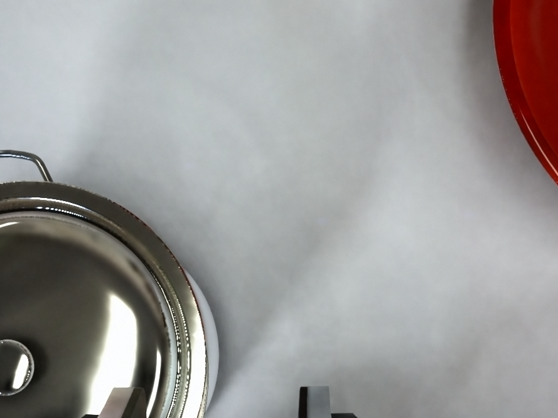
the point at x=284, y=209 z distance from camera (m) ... 0.282
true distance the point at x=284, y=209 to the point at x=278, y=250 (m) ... 0.016
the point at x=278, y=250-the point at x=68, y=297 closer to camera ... point at x=68, y=297
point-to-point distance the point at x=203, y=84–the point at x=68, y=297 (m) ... 0.112
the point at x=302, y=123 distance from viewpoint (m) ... 0.285
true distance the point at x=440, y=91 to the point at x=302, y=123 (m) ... 0.053
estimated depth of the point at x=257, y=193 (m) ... 0.282
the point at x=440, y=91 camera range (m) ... 0.285
